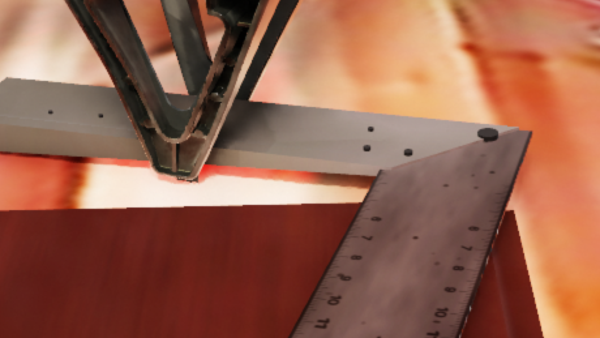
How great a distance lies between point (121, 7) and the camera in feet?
1.251

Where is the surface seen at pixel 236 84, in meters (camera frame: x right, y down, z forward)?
(-0.017, -0.023, 0.373)

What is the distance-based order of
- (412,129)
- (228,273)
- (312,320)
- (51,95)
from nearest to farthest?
(312,320)
(228,273)
(412,129)
(51,95)

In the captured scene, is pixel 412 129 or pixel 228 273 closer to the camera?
pixel 228 273

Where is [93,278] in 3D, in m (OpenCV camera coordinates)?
(-0.051, 0.027, 0.344)

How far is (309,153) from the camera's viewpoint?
39.1 cm

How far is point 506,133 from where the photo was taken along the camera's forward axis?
0.399 metres

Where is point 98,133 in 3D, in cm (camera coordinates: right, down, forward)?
(-5.9, -1.0, 40.7)

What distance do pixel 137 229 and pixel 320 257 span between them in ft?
0.166

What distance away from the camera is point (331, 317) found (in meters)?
0.318

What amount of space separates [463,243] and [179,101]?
11.9 cm

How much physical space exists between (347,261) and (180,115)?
0.261 ft

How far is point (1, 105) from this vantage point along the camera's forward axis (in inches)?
16.85

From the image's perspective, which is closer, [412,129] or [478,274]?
[478,274]

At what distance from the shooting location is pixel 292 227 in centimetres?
36.3

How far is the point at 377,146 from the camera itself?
0.394 metres

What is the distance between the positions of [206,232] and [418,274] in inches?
2.40

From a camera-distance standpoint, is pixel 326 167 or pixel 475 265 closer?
pixel 475 265

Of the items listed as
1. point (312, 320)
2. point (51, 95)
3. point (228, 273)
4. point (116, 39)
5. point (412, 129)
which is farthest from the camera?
point (51, 95)

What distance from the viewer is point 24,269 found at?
0.349 m

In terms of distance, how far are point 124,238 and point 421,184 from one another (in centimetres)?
8.1

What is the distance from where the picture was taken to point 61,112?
0.421m
